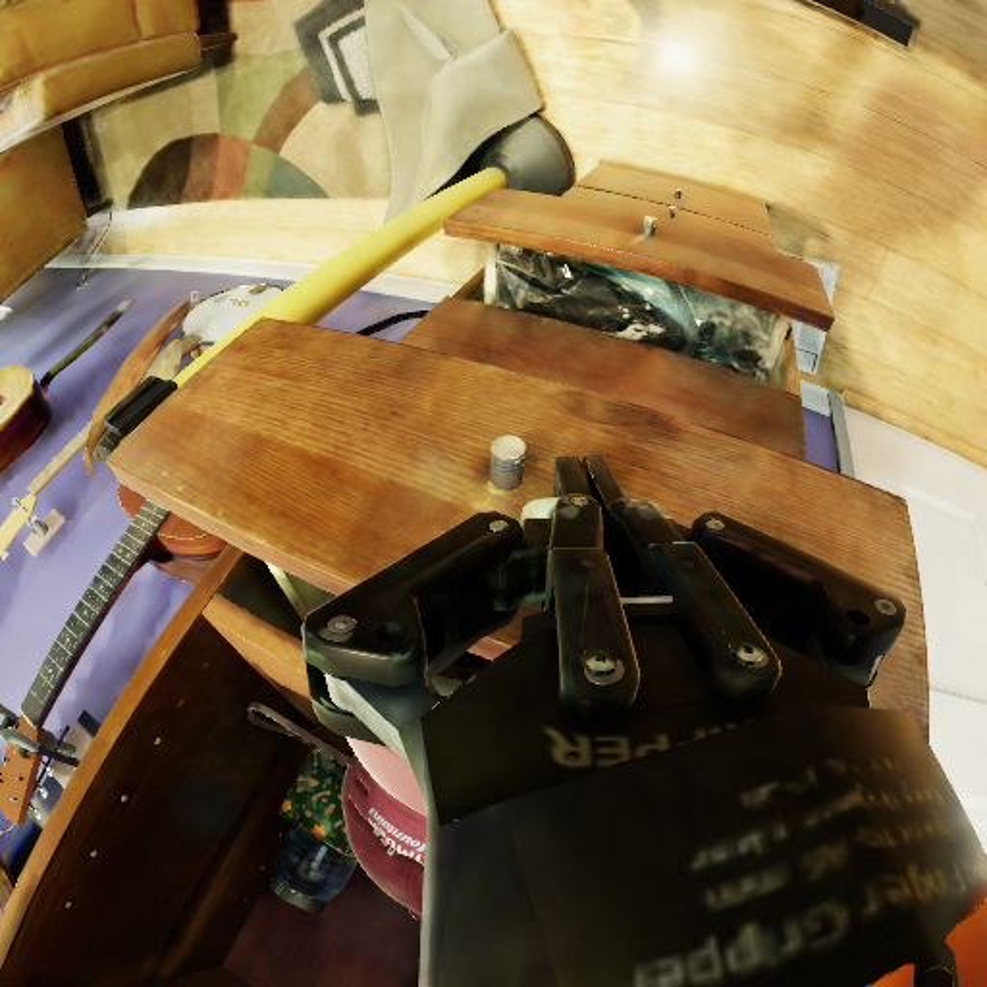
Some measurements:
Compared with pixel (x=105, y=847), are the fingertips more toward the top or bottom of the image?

top

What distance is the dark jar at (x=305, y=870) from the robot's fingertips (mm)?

435 mm

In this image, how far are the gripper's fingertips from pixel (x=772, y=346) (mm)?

364 mm

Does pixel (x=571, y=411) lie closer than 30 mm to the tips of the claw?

no

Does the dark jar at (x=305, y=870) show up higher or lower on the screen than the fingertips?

lower

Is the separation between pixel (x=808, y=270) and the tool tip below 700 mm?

yes

